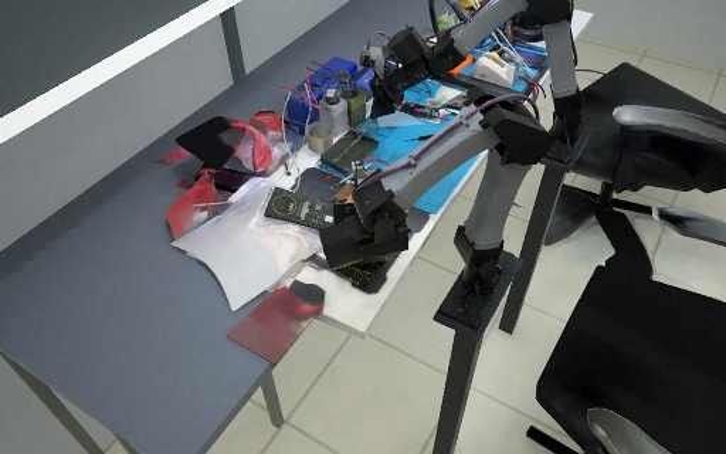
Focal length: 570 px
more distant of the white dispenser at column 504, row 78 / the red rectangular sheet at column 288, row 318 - The white dispenser.
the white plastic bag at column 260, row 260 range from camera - 1.16 metres.
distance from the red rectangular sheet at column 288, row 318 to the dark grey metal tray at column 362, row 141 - 0.55 metres.
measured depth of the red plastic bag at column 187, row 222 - 1.25 metres.
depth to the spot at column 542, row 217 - 1.64 metres.
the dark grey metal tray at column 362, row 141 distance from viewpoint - 1.45 metres.
